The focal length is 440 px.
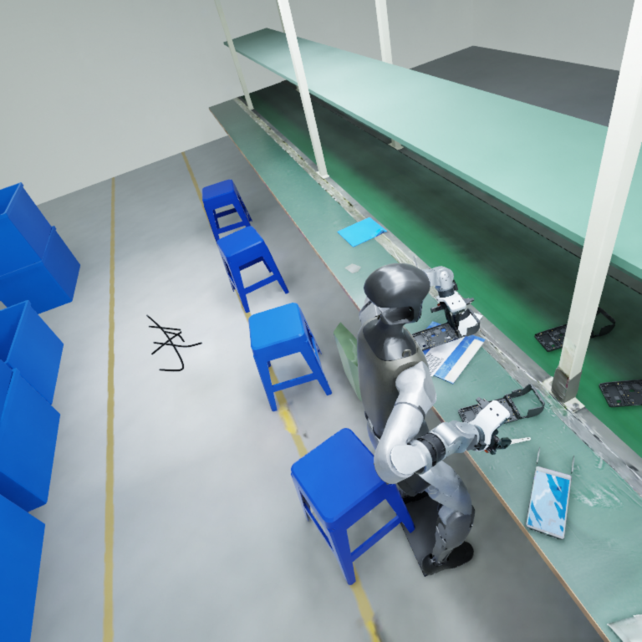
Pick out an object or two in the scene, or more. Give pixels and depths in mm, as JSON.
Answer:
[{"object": "post", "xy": [613, 180], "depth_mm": 774}, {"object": "black plastic housing", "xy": [420, 338], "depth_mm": 1440}, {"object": "blue stool", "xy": [281, 321], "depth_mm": 2195}]

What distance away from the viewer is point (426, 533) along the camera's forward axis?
1.73 m

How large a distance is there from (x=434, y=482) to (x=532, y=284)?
0.81m

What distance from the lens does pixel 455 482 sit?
1267mm

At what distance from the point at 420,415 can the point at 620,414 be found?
2.084 ft

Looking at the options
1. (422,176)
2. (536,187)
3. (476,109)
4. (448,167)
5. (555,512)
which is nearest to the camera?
(555,512)

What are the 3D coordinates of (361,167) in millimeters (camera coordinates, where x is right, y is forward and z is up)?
(240, 2591, 910)

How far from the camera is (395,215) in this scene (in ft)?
6.94

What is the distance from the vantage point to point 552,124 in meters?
1.38

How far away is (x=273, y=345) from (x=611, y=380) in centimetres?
136.0

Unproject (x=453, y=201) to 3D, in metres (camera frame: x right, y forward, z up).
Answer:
(0.633, 2.087, 0.569)

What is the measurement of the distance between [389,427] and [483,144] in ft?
3.28

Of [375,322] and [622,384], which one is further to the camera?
[622,384]

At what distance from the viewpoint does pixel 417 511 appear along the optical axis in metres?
1.79

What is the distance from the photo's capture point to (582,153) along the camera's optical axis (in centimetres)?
120.9

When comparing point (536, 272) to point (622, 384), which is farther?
point (536, 272)

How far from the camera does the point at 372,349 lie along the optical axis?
3.398 ft

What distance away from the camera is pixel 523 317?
4.806 ft
